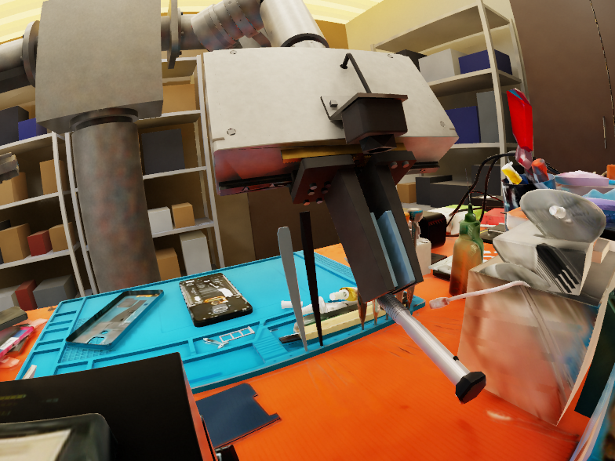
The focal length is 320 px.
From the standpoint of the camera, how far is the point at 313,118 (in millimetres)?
160

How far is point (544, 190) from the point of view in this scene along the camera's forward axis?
166mm

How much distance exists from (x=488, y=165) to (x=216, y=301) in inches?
69.07

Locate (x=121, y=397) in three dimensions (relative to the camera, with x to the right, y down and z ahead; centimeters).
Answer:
(-5.9, 5.4, 7.9)

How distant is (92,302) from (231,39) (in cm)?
42.9

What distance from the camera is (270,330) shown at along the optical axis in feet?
1.05

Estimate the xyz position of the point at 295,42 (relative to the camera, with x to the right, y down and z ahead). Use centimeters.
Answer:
(-0.8, -13.9, 20.5)

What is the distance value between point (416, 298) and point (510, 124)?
1741 mm

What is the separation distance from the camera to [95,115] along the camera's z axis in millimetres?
499

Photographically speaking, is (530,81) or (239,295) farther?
(530,81)

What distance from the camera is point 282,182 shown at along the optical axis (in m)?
0.17

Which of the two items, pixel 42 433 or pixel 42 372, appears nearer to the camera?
pixel 42 433

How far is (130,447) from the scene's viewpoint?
2.35 inches

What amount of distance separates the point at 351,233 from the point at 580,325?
0.15 meters

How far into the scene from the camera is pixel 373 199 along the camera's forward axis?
0.565ft

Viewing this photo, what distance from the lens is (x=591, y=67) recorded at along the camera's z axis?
85.5cm

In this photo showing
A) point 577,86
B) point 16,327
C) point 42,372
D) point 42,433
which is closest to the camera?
point 42,433

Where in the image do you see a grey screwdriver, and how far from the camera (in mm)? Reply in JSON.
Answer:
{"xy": [429, 343], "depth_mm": 122}
